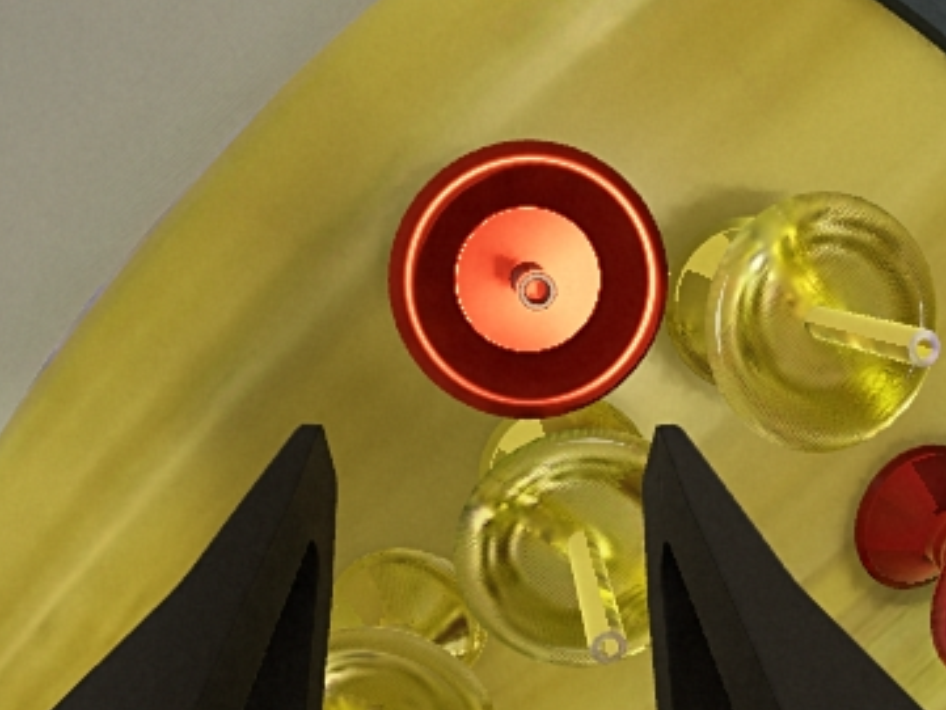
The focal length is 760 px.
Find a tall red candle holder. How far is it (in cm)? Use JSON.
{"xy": [575, 271], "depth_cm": 20.2}
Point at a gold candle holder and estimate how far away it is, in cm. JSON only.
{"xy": [745, 297], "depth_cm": 19.9}
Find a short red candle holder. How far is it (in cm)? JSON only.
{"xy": [913, 522], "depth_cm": 26.1}
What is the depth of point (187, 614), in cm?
6.3
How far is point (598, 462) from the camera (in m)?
0.203
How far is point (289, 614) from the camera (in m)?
0.090
